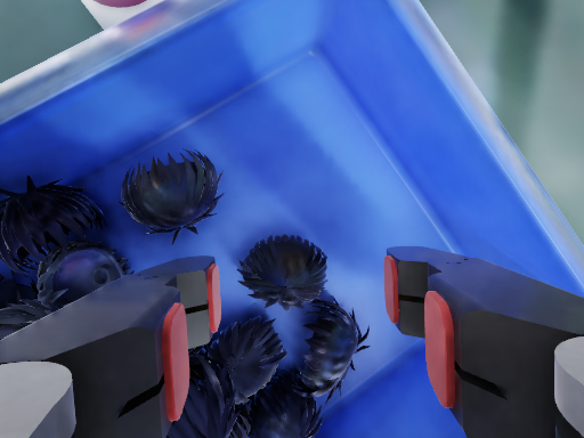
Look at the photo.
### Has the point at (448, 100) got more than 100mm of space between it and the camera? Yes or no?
yes

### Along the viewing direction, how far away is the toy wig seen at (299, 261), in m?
approximately 0.219m

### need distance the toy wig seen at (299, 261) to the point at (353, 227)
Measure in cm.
approximately 6.6cm

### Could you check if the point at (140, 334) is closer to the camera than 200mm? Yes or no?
yes

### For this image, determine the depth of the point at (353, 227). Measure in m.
approximately 0.265m

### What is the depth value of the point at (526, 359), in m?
approximately 0.083m

